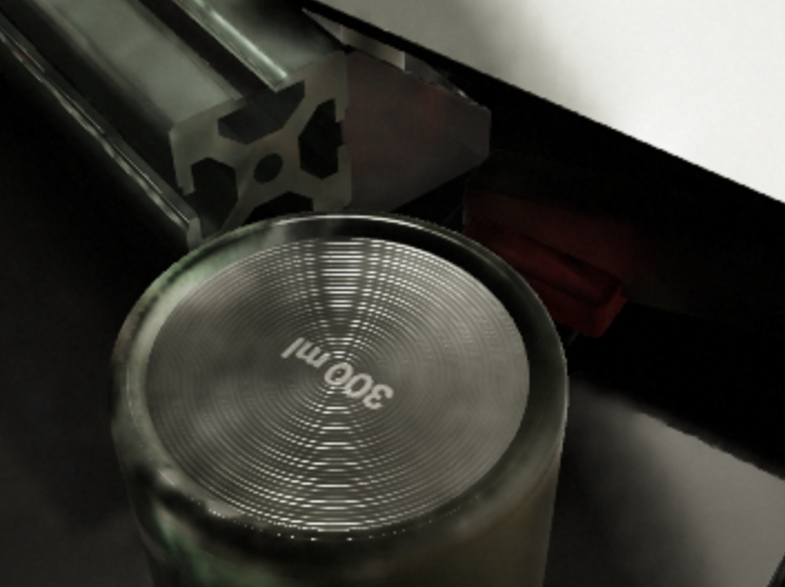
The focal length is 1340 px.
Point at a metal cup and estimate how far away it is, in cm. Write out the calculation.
Location: (305, 423)
Edge pixels: (133, 510), (553, 510)
Size in the image = 553 - 133 = 420 px
True size ~ 5.3 cm
Distance = focal length * true size / size in the image = 1340 * 5.3 / 420 = 16.9 cm
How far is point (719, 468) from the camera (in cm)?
25.0
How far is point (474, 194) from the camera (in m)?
0.266
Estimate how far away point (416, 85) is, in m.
0.274
